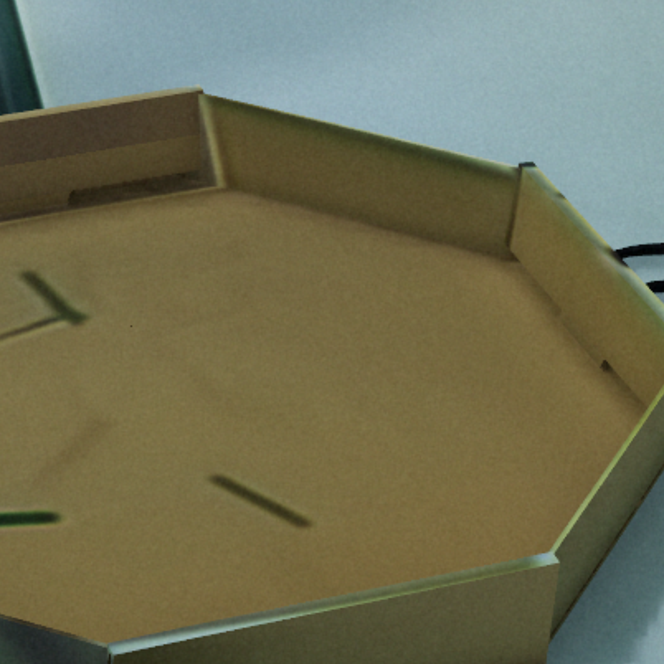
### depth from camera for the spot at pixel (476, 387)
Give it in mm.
Approx. 1080 mm.

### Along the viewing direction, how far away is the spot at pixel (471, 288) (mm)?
Approx. 1136 mm.

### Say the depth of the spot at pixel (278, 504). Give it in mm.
Approx. 1019 mm.

